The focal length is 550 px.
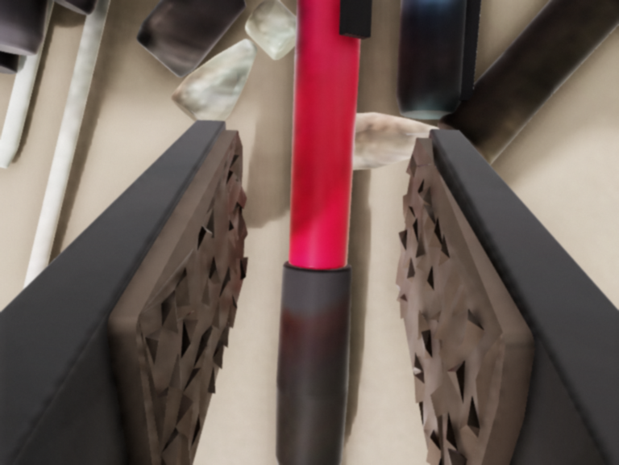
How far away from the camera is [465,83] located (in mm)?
88

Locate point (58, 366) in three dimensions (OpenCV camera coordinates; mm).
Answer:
(-14, 8, 32)

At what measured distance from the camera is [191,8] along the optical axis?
0.284 feet

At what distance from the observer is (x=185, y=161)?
0.202ft

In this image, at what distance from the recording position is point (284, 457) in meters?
0.089

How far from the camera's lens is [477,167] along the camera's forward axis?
63 millimetres

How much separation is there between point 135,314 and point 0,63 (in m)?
0.073

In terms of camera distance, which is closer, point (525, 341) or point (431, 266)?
point (525, 341)

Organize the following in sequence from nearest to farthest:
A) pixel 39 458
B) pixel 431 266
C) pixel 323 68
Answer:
1. pixel 39 458
2. pixel 431 266
3. pixel 323 68

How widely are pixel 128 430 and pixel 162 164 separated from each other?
3.0 cm

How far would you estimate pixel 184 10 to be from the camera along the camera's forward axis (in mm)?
86

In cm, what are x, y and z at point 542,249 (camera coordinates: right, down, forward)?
(1.9, 0.1, 4.6)

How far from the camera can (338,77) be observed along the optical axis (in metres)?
0.081

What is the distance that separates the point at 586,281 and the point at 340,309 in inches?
1.89

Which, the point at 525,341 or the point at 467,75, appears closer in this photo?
the point at 525,341

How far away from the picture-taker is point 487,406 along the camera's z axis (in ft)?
0.129

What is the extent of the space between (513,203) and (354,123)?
36 millimetres
